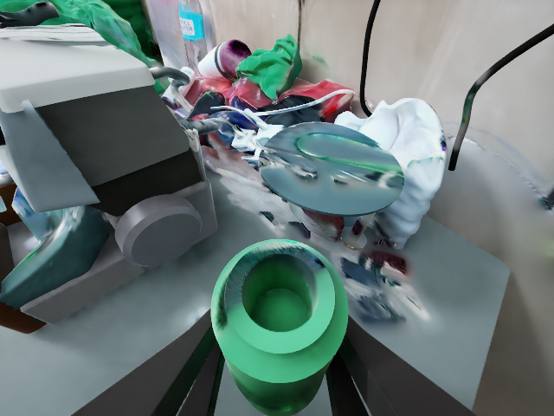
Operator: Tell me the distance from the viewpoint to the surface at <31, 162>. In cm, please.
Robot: 13.9 cm
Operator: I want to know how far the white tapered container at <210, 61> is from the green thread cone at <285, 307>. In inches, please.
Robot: 23.3 in
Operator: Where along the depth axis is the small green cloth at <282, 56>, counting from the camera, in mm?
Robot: 361 mm
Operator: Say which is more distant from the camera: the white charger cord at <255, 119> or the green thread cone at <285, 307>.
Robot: the white charger cord
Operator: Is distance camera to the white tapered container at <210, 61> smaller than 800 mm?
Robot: yes
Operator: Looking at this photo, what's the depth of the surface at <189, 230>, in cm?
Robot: 22.5 cm
